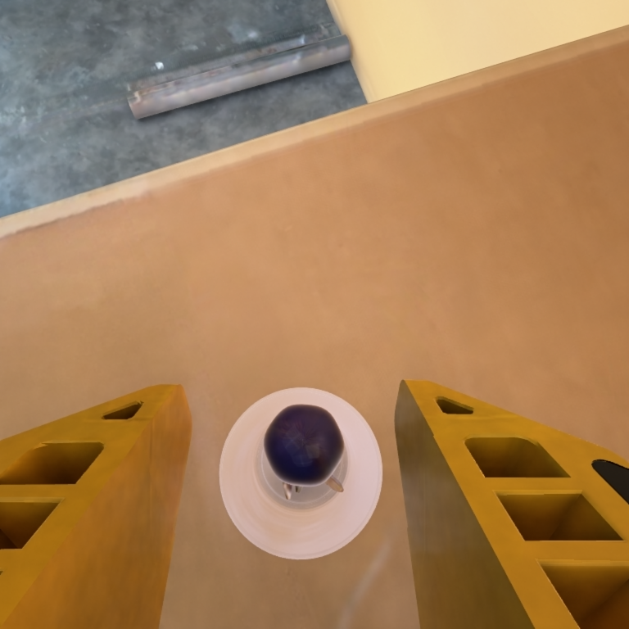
Looking at this photo, is point (464, 477) or the pipe near (200, 82) farther from where the picture was taken?

the pipe near (200, 82)

Between point (436, 400) and point (465, 567), which is further from where the shot was taken?

point (436, 400)

whats closer to the camera point (112, 487) or point (151, 107)

point (112, 487)

How long would a straight line from point (124, 581) to the pipe near (200, 82) be, in cm?

112.0 centimeters

Find the distance between point (53, 478) and the camera. Answer in cm.

7.3 centimeters

How much distance separates the camera from point (124, 581), in cm?

6.6 centimeters

